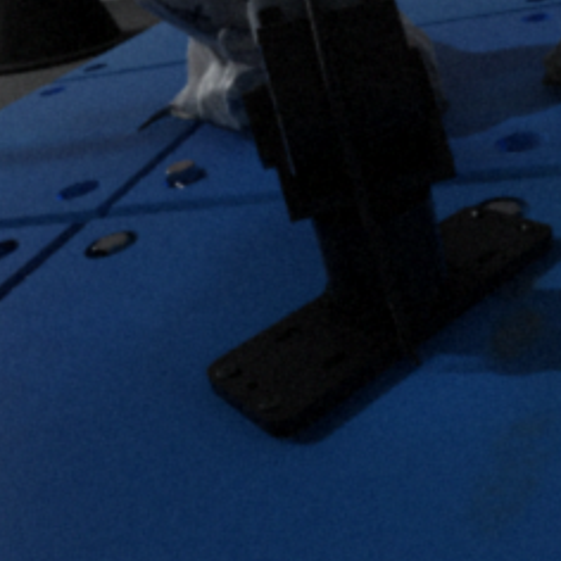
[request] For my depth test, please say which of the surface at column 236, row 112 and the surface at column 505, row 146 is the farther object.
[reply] The surface at column 236, row 112, I'd say.
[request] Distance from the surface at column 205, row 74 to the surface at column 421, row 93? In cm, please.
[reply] It comes to 47.8 centimeters.
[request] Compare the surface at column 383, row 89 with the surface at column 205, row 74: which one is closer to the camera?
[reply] The surface at column 383, row 89.
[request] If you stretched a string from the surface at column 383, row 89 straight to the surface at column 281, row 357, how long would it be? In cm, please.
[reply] Looks like 13.9 centimeters.
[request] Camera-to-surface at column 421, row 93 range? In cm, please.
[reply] Estimated at 35.1 centimeters.
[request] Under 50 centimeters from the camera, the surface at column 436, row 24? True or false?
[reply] False
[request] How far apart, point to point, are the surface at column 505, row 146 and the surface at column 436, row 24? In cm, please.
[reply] They're about 43.7 centimeters apart.
